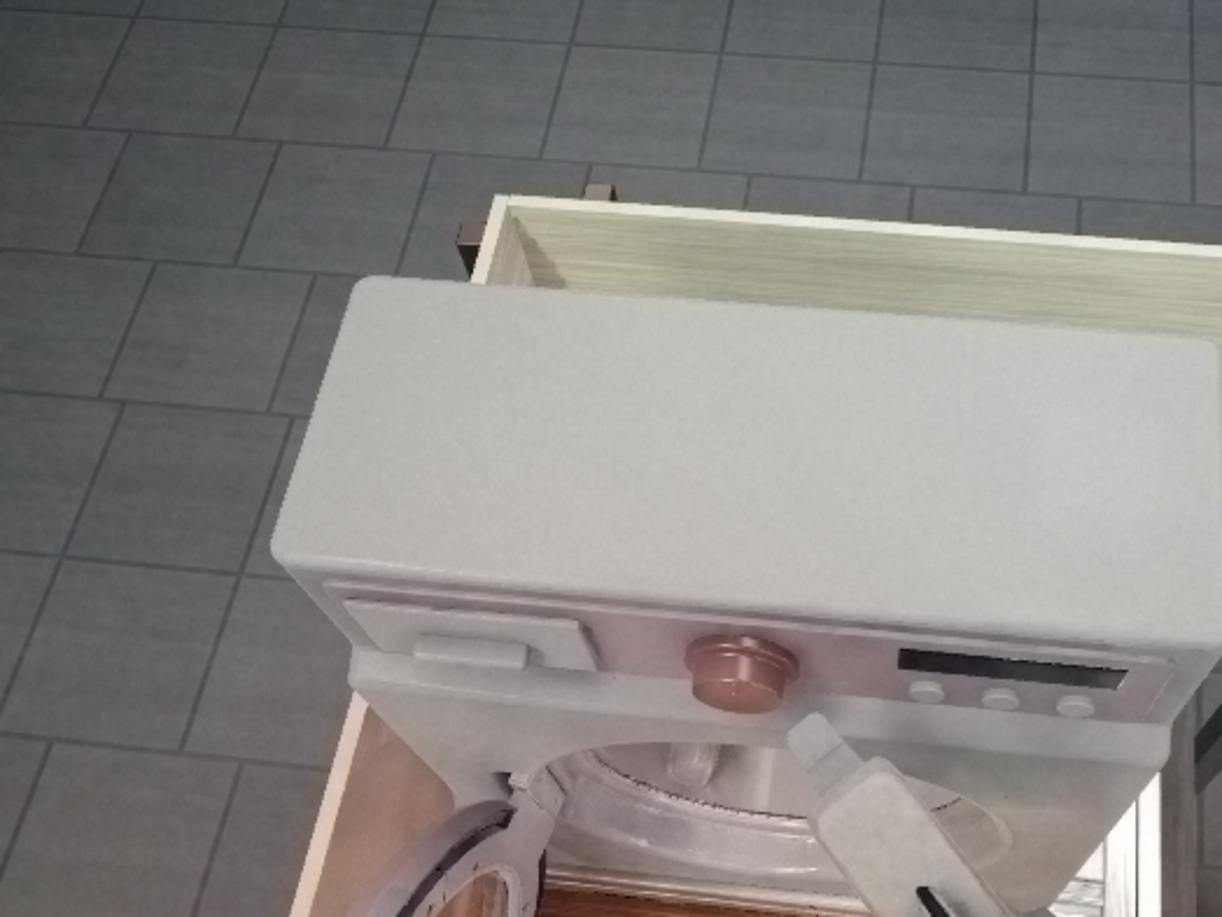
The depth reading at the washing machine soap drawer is 0.530 m.
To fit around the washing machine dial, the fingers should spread 0.045 m.
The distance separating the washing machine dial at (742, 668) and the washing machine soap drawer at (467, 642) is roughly 0.121 m.
